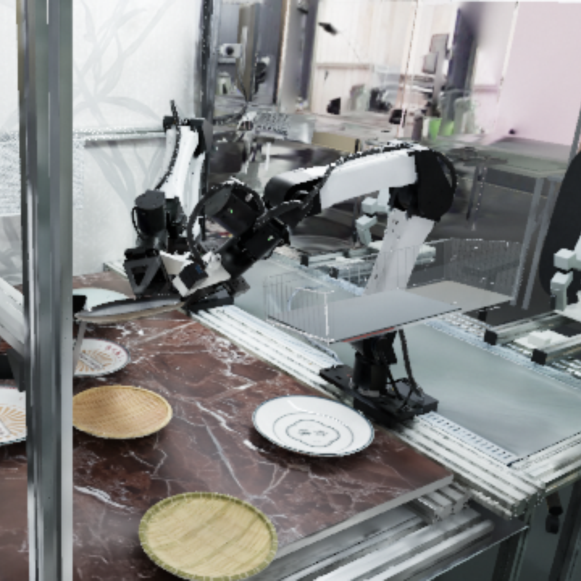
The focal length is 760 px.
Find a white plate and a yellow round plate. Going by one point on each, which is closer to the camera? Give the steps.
White plate: at (341, 436), depth ≈ 126.3 cm
Yellow round plate: at (181, 549), depth ≈ 96.3 cm
Compare the depths: 96.3 < 126.3
Answer: yellow round plate
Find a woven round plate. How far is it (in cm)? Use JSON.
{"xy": [120, 404], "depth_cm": 131.5}
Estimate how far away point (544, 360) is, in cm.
158.2
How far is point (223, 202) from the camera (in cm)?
113.3
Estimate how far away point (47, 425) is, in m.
0.622
